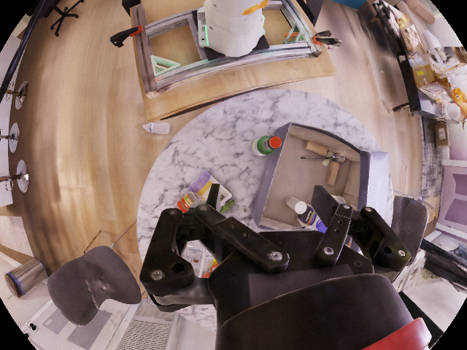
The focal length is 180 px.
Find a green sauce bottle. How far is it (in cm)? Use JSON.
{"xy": [263, 148], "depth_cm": 41.3}
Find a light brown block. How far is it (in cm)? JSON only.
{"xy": [311, 146], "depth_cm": 51.3}
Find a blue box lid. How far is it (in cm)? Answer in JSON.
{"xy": [369, 184], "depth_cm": 40.8}
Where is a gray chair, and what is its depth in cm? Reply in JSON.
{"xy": [68, 287], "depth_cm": 62.8}
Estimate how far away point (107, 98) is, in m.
1.165
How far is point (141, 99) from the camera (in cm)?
118.8
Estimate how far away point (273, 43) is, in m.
0.447
